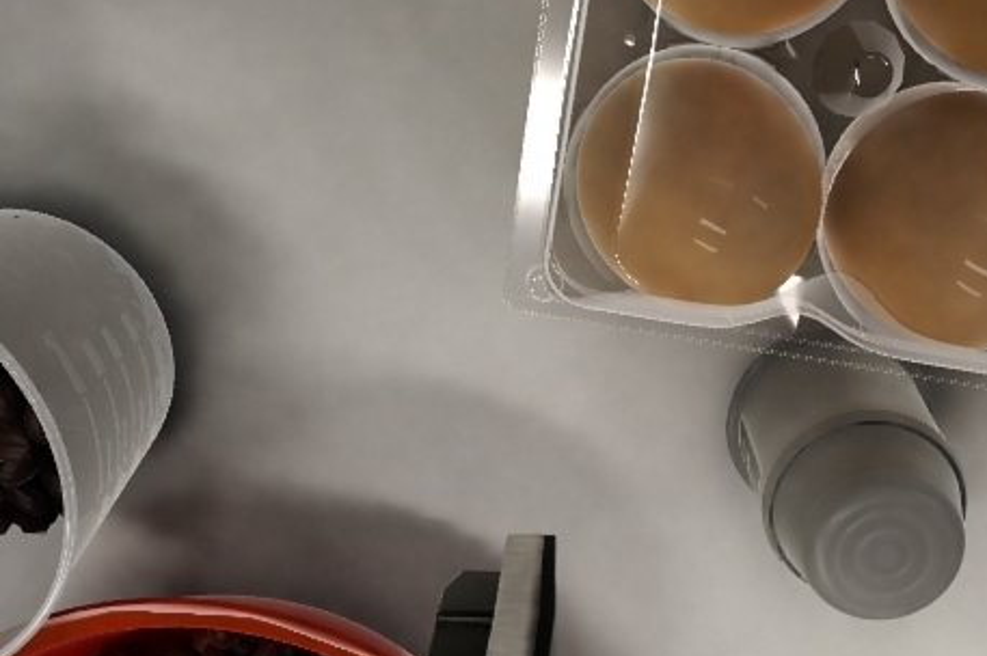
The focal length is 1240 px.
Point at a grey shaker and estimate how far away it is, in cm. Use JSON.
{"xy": [860, 501], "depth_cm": 21.6}
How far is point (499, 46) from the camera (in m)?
0.26
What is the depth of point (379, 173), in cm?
26.9
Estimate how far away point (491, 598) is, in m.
0.15
